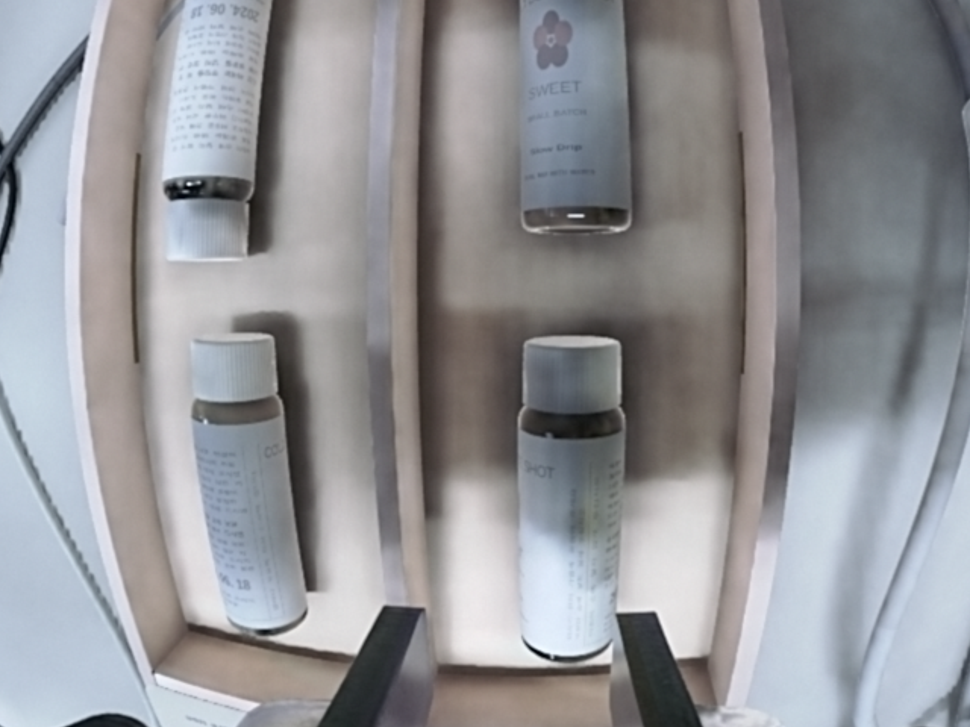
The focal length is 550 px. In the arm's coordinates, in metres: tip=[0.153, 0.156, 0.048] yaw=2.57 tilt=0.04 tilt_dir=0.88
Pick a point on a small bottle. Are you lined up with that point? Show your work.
Small bottle: at (552, 94)
Going straight down, the gripper lands at: (523, 566)
Gap right in the picture ≈ 0.006 m
Gap up in the picture ≈ 0.104 m
Picture right, in the arm's axes = (cos(yaw), sin(yaw)) = (cos(2.57), sin(2.57)) = (-0.841, 0.541)
Picture up, in the arm's axes = (-sin(yaw), cos(yaw)) = (-0.541, -0.841)
Move = gap right · picture right + gap up · picture up = 0.006 · (-0.841, 0.541) + 0.104 · (-0.541, -0.841) = (-0.061, -0.084) m
New position = tip + move = (0.153, 0.156) + (-0.061, -0.084) = (0.092, 0.072) m
Distance to move = √((-0.061)² + (-0.084)²) = 0.104 m
Lined up (within 0.02 m)? 0.104 ≥ 0.02, so no
